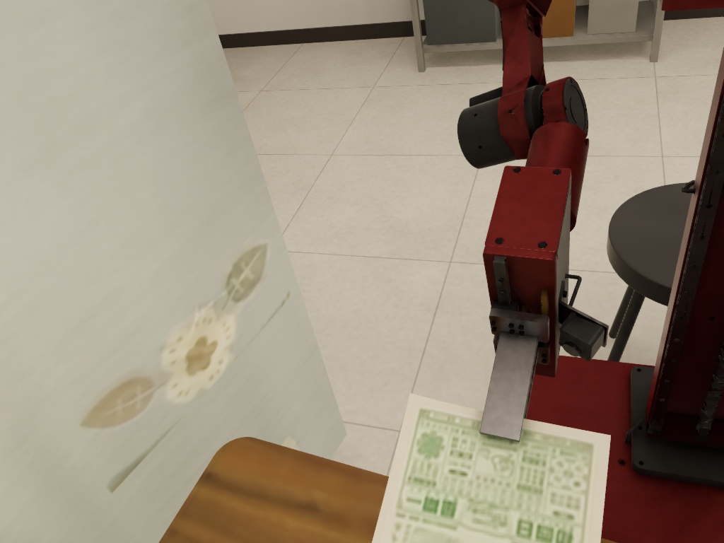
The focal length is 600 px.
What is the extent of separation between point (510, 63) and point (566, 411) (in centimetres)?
61.9

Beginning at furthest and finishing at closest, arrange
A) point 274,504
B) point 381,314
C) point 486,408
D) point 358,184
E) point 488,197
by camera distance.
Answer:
point 358,184 > point 488,197 > point 381,314 > point 274,504 > point 486,408

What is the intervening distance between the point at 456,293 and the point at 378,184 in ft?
2.148

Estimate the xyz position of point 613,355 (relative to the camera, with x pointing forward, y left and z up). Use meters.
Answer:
(1.181, -0.492, -0.165)

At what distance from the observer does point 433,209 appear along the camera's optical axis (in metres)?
2.026

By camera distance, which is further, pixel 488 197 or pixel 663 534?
pixel 488 197

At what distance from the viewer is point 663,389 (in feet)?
2.614

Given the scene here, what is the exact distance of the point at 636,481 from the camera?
86.3 cm

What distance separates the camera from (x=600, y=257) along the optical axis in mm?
1714

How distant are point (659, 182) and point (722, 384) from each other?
4.333 ft

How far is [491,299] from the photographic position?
408 mm

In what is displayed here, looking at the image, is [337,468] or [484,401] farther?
[484,401]

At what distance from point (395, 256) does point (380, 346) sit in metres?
0.371

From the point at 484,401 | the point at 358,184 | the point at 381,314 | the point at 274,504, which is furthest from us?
the point at 358,184

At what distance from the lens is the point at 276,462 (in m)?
0.530

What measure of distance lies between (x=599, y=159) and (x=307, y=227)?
1.032m

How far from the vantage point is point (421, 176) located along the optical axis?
219.1cm

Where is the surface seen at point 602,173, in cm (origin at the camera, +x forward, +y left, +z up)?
(201.0, -79.9, 32.6)

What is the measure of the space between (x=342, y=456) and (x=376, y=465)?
8.4cm

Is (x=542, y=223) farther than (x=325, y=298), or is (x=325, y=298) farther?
(x=325, y=298)

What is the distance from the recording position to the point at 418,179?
2.176 m

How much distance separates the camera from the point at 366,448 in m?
1.381

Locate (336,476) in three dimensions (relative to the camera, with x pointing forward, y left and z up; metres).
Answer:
(0.510, 0.021, -0.173)
